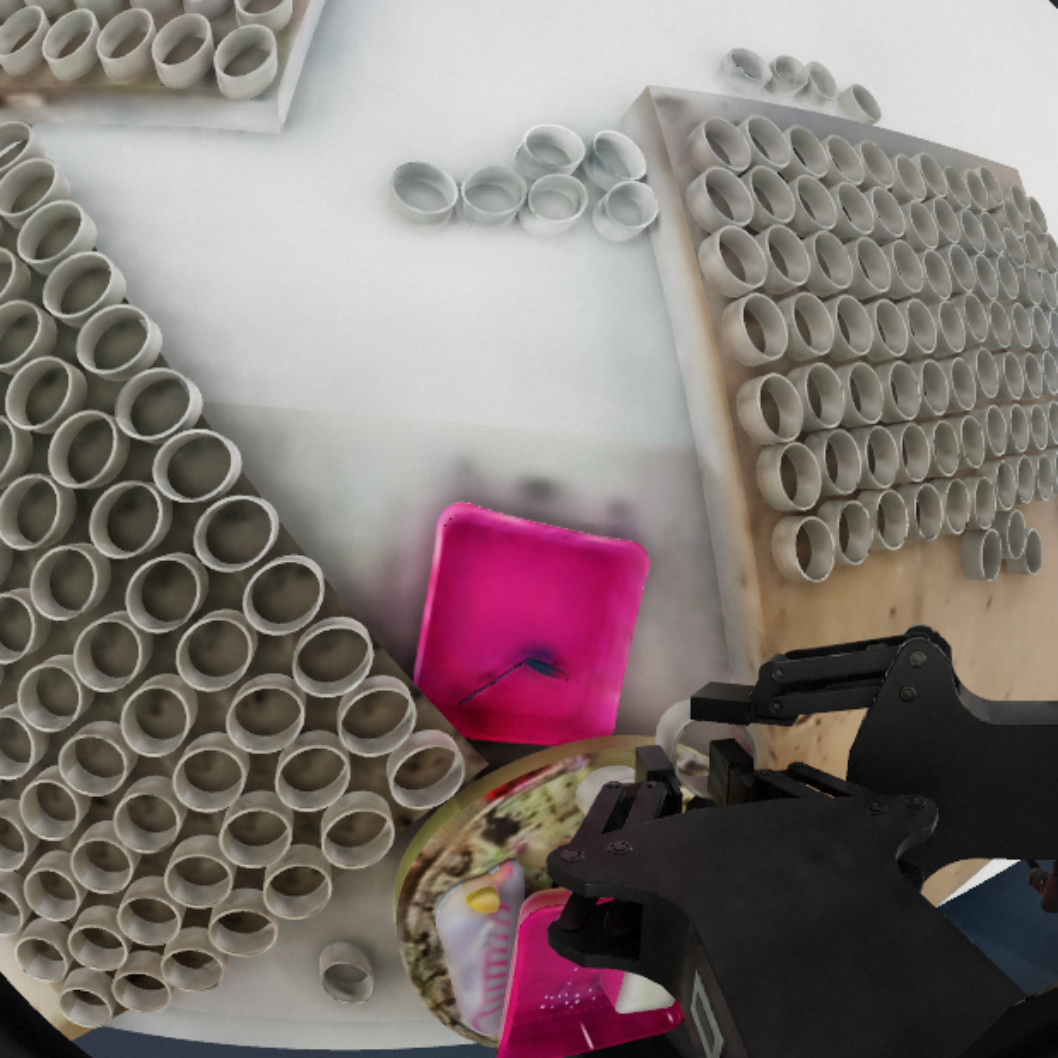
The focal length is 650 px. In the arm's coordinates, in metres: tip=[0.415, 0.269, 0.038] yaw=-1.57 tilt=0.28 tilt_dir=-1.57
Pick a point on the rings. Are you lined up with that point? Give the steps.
Rings: at (971, 223)
Where the gripper would land: (674, 761)
Error right in the image ≈ 0.315 m
Error up in the image ≈ 0.274 m
Image right, in the arm's axes = (cos(yaw), sin(yaw)) = (cos(-1.57), sin(-1.57)) = (0.001, -1.000)
Image up, in the arm's axes = (-sin(yaw), cos(yaw)) = (1.000, 0.001)
Move = error right × image right + error up × image up = 0.315 × (0.001, -1.000) + 0.274 × (1.000, 0.001) = (0.274, -0.315) m
Goal = tip + move = (0.415, 0.269) + (0.274, -0.315) = (0.689, -0.046) m
Distance to move = √(0.274² + (-0.315)²) = 0.417 m
Lined up (within 0.02 m)? 0.417 ≥ 0.02, so no
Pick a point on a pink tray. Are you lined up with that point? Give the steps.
Pink tray: at (472, 609)
Where the gripper would land: (674, 761)
Error right in the image ≈ -0.038 m
Error up in the image ≈ 0.034 m
Image right, in the arm's axes = (cos(yaw), sin(yaw)) = (cos(-1.57), sin(-1.57)) = (0.001, -1.000)
Image up, in the arm's axes = (-sin(yaw), cos(yaw)) = (1.000, 0.001)
Move = error right × image right + error up × image up = -0.038 × (0.001, -1.000) + 0.034 × (1.000, 0.001) = (0.034, 0.038) m
Goal = tip + move = (0.415, 0.269) + (0.034, 0.038) = (0.449, 0.307) m
Distance to move = √(0.034² + 0.038²) = 0.051 m
Lined up (within 0.02 m)? 0.051 ≥ 0.02, so no
